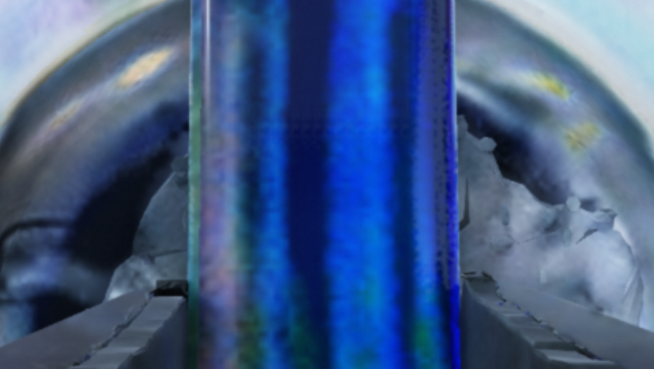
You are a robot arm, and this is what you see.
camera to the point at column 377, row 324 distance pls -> 9.5 cm
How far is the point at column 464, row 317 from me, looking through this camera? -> 9.5 cm
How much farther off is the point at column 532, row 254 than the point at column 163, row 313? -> 5.8 cm
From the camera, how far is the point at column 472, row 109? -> 15.2 cm
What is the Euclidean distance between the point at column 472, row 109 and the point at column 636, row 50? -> 2.3 cm
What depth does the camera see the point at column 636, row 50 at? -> 13.7 cm
